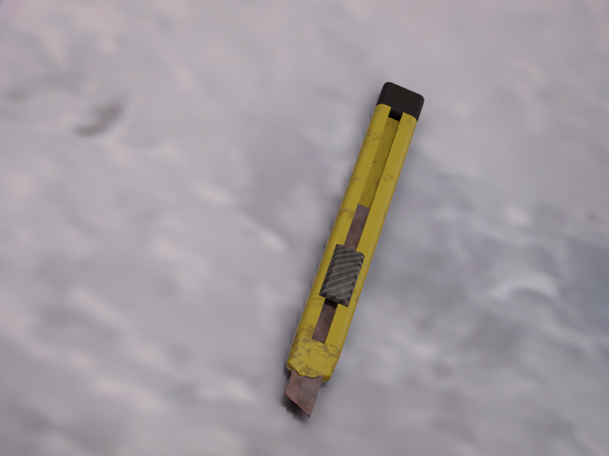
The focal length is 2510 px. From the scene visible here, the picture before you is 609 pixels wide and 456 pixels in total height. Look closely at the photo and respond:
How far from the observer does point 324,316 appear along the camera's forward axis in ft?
2.328

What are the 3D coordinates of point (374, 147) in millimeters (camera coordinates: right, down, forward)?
(21, -24, 757)

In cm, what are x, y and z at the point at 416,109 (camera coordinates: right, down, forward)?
(3.5, -3.7, 77.4)

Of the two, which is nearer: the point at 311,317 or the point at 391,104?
the point at 311,317

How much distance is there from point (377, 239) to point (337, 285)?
0.027 meters

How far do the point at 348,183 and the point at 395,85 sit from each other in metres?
0.046

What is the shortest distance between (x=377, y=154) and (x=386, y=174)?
0.011 meters

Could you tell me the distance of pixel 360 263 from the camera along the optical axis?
0.721 meters

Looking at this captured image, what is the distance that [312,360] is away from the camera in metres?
0.695

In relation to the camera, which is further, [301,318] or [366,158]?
[366,158]

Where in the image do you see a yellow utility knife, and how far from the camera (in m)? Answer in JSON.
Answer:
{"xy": [391, 137], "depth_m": 0.767}

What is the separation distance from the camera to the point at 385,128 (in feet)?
2.523

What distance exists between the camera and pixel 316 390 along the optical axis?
27.20 inches

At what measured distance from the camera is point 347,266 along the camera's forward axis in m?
0.717

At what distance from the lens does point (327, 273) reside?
71.6 cm

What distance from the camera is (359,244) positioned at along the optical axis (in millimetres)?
729
